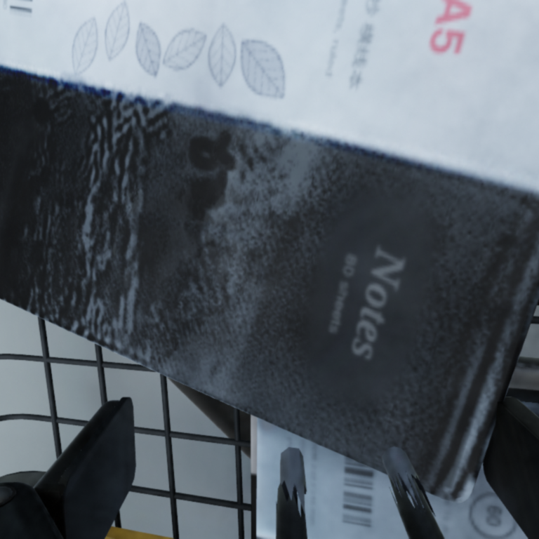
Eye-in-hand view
Input: How far is the spot at (215,386) from the tool's pointing line, up or down, in the wrist camera image?
Output: up 0.3 cm
Input: Determine the lateral and vertical displacement of the end effector required to align it with the spot at (219,82) in the gripper's own frame.
Output: left 2.3 cm / up 8.8 cm
Input: Find: distance between gripper tips and the spot at (142,203).
Output: 7.7 cm
Input: Work out how far the spot at (219,82) is from the camera's viewpoint.
Output: 12.6 cm
Input: With respect to the gripper, is the spot at (215,386) located on the left or on the right?
Output: left
